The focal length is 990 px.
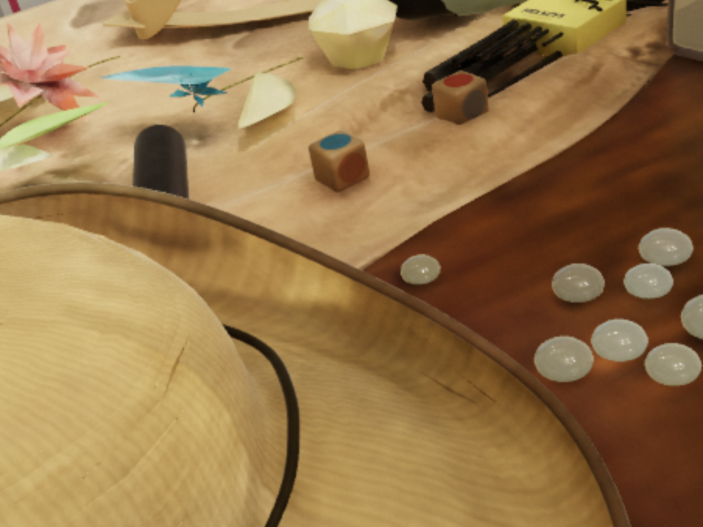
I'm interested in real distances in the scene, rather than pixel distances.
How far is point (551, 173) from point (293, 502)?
25.8 cm

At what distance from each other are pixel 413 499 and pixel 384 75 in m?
0.330

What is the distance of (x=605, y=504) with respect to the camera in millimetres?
260

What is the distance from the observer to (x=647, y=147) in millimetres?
448

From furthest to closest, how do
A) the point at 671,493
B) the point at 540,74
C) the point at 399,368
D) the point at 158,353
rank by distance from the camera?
the point at 540,74
the point at 399,368
the point at 671,493
the point at 158,353

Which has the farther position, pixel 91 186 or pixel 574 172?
pixel 574 172

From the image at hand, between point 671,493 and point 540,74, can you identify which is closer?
point 671,493

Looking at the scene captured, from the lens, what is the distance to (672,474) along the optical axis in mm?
294

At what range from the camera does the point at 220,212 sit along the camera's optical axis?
1.092 ft

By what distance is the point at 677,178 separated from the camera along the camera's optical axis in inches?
16.65

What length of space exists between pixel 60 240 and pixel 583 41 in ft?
1.195

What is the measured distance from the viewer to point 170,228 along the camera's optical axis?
0.338m

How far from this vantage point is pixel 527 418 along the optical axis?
0.970 feet

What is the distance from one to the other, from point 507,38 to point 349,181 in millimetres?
141

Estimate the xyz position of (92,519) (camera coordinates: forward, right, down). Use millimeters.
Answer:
(174, -46, 45)

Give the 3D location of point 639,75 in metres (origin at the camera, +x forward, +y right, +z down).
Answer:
(0.500, 0.144, -0.094)

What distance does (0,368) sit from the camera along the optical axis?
0.596 ft
